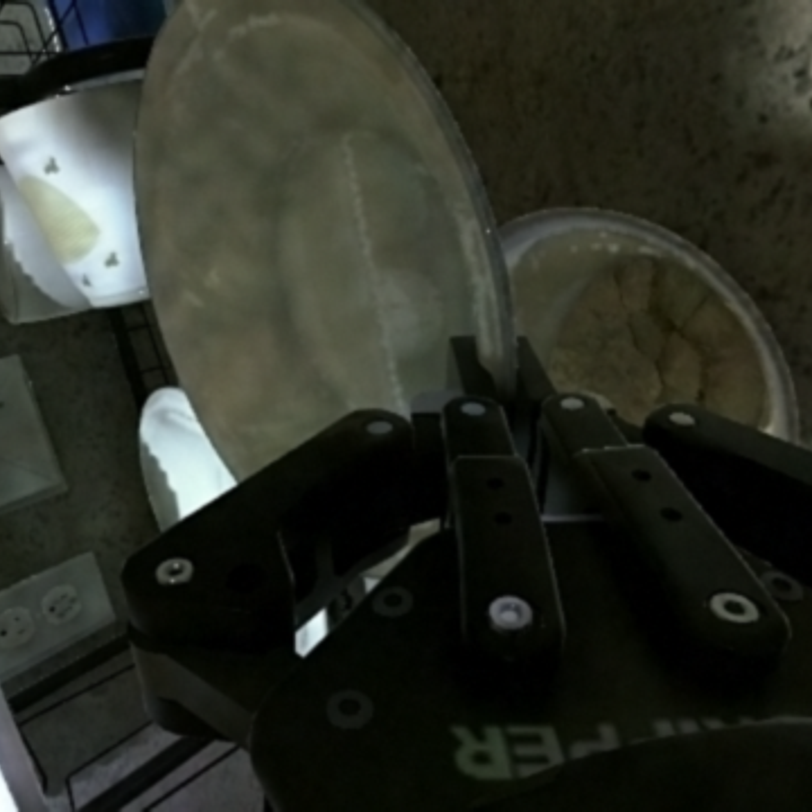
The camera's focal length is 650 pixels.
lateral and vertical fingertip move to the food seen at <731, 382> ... right 10.3 cm; down 3.3 cm
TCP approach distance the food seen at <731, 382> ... 5.5 cm
